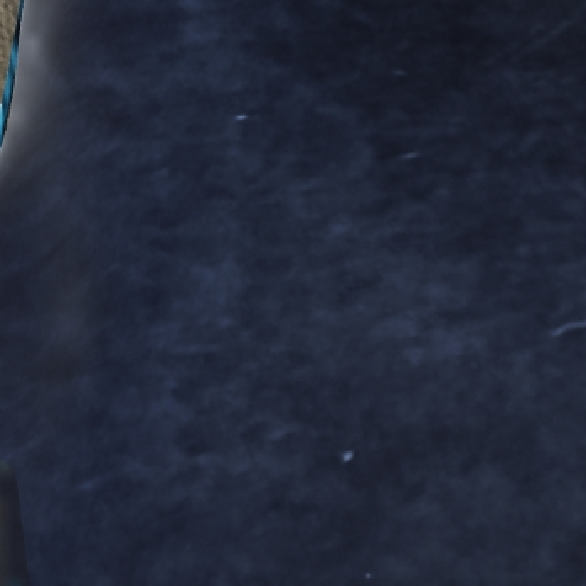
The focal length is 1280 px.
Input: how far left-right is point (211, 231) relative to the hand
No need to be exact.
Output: Seen from the wrist camera, point (211, 231) is offset from the fingertips by 2 inches left.
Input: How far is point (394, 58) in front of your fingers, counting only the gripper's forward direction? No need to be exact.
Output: Measured along the approach axis, the fingertips are short of point (394, 58) by 6 inches.
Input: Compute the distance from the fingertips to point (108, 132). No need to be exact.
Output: Straight-line range from the fingertips to point (108, 132): 7 inches.
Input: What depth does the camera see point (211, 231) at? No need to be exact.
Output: The distance between the lens and point (211, 231) is 10 inches.
